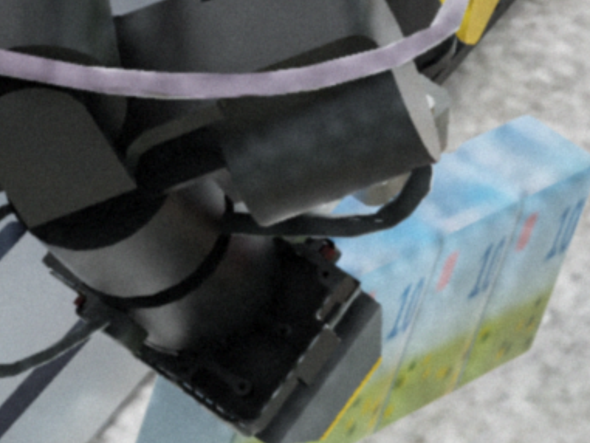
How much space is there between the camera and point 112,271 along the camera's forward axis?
1277mm

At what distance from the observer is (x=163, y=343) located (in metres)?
1.35

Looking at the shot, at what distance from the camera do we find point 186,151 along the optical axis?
1254mm

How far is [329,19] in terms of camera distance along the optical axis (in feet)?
4.06

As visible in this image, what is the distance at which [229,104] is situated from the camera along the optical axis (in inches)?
48.95

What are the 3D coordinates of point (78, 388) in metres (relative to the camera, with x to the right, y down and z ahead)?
(-0.093, 0.072, 1.789)

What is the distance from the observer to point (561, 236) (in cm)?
154.3

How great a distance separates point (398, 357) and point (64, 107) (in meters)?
0.31

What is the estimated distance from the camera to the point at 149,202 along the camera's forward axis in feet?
4.12

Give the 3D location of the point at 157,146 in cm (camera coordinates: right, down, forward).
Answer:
(-4.2, -2.3, 125.6)

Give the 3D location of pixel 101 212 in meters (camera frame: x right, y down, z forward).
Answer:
(-0.059, -0.003, 1.256)

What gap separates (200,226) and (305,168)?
4.7 cm

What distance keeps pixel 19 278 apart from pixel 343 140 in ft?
1.97

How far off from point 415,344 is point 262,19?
0.27 m

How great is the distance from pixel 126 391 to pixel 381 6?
0.54m

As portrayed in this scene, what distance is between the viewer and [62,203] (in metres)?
1.23

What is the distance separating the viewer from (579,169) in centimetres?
152.8
